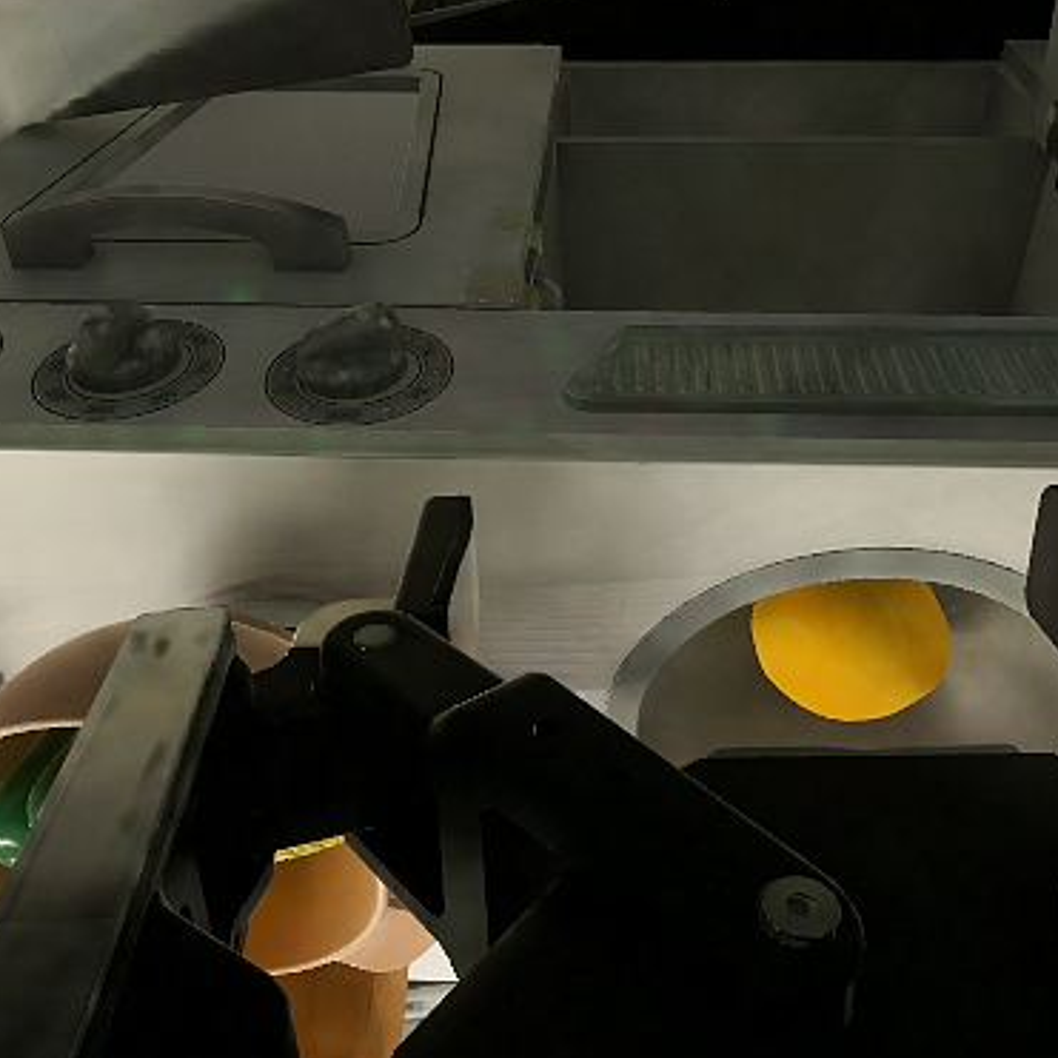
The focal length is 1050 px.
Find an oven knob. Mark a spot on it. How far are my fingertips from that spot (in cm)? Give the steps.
Where the fingertips would meet: pixel (739, 507), depth ≈ 17.3 cm
Oven knob: pixel (124, 340), depth ≈ 32.6 cm
Forward = object depth - fingertip depth = 32.6 - 17.3 = 15.3 cm
Right of the fingertips ≈ -16.6 cm
Down from the fingertips ≈ -4.2 cm
Distance = √(forward² + right² + down²) = √(15.3² + (-16.6)² + (-4.2)²) = 23.0 cm
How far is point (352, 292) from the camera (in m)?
0.372
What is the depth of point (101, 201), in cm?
37.3
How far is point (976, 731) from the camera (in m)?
0.387
